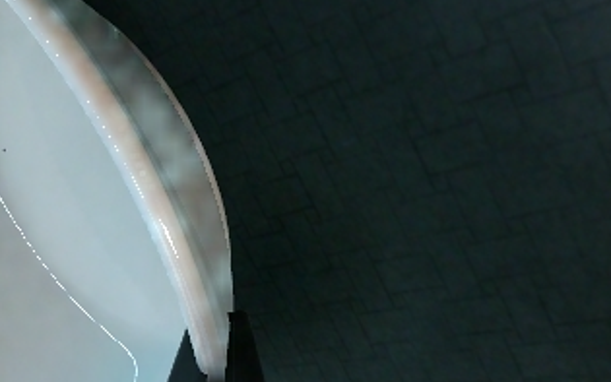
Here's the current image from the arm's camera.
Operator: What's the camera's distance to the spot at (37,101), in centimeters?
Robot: 18.3 cm
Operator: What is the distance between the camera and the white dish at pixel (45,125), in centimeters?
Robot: 18.5 cm
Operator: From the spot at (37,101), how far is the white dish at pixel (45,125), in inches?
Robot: 0.2 in
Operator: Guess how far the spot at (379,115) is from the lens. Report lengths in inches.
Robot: 6.5 in
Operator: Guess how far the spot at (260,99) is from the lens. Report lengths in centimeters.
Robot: 18.0 cm
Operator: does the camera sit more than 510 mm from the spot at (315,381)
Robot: no
